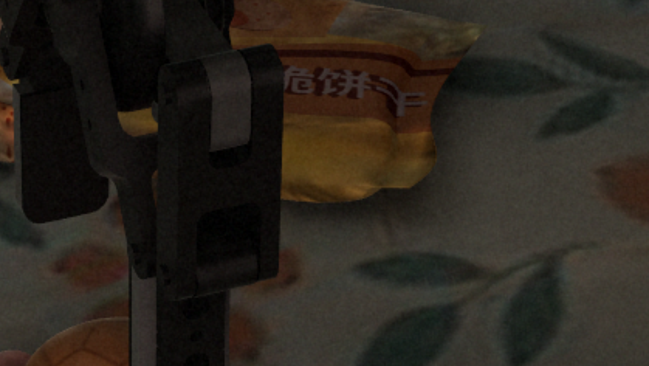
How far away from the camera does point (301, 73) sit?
1.101 metres

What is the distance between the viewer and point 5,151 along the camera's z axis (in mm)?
1085

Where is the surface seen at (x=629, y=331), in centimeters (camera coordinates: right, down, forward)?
(7.9, 3.8, 103.6)

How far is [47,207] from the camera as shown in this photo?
0.974 meters

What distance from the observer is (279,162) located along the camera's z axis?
2.819 ft

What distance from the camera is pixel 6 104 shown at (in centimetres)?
108.3

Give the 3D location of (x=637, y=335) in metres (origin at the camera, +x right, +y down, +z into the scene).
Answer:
(0.080, 0.039, 1.034)

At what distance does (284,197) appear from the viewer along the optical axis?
1.075m

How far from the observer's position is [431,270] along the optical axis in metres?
1.055

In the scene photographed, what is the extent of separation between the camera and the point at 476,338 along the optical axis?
103.1cm

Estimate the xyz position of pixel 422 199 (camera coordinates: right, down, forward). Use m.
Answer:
(0.026, 0.004, 1.082)

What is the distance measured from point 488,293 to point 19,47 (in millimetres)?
167

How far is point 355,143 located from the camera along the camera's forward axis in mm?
1075
